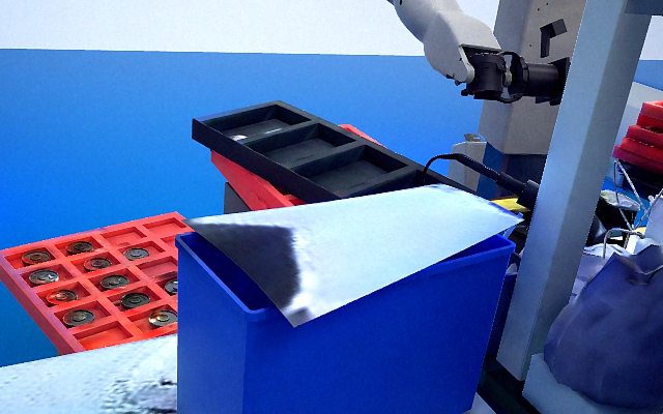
**Now find how far the black parts tray at [322, 168] is from point [376, 267]. Give it in centimeters. Reply in plain English.**
Around 71.6 cm, point to point.

**What is the distance between the camera and the black parts tray at [322, 168]? Give it in centimeters. Reply in plain English.**
Roughly 128.5 cm from the viewpoint.

**Please compare point [385, 189] and point [376, 267] and say which is nearer to the camera. Reply in plain English.**
Going with point [376, 267].

